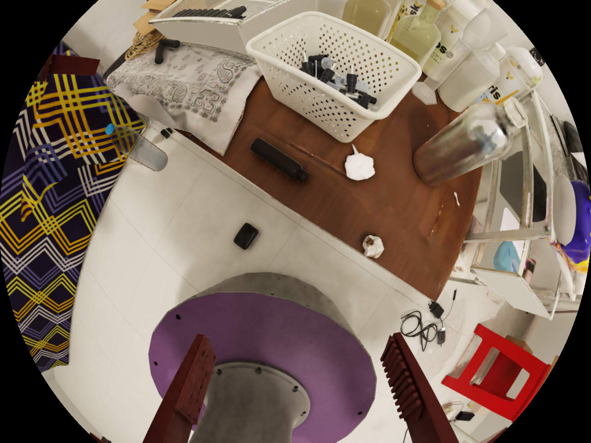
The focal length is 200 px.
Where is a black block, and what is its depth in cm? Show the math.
Position in the image: (243, 237)
Edges: (239, 246), (253, 226)
Size in the image = √((253 − 239)² + (246 − 226)²) = 24 px
Actual size ≈ 8.0 cm
Distance from the camera = focal length × actual size / size in the image = 200 × 8.0 / 24 = 66.7 cm
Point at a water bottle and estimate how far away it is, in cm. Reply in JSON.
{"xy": [133, 147], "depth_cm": 48.3}
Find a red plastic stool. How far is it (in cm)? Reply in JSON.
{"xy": [489, 340], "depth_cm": 50.1}
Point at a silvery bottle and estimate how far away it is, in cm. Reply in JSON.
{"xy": [470, 151], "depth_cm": 16.2}
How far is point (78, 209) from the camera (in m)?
0.528
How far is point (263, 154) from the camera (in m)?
0.260
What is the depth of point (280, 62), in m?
0.179
